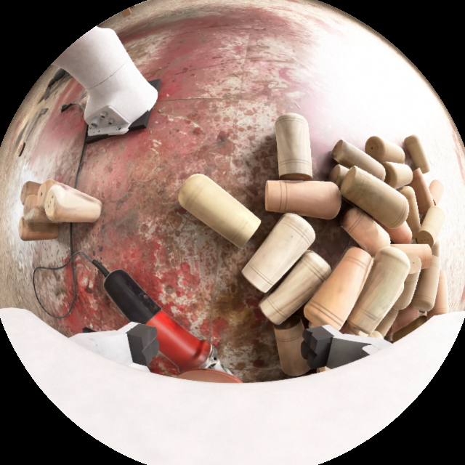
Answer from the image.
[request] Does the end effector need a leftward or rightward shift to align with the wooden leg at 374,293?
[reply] That's right.
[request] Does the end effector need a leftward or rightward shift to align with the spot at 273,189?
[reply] That's right.
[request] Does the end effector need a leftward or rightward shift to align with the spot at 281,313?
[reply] That's right.
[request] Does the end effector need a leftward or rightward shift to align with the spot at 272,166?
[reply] That's right.
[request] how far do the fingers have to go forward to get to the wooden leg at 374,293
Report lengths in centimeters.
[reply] 10 cm or so.
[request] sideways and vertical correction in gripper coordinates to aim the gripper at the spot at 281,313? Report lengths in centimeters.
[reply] Shift 8 cm right and 5 cm down.
